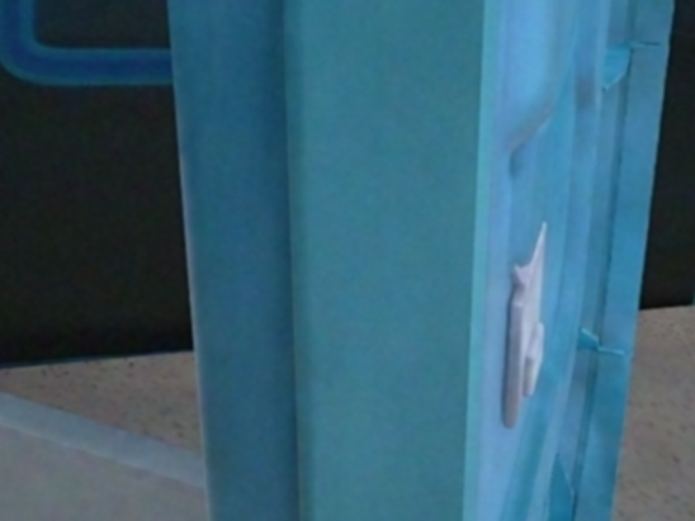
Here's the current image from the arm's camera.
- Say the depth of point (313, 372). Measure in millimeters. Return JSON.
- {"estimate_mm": 75}
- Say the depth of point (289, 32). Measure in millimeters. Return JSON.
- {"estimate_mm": 65}
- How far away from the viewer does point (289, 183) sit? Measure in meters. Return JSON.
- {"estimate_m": 0.070}
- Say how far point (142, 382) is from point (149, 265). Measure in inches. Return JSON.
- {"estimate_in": 2.1}
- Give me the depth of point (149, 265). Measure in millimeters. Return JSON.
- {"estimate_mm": 683}
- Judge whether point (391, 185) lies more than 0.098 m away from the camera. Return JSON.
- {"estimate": false}
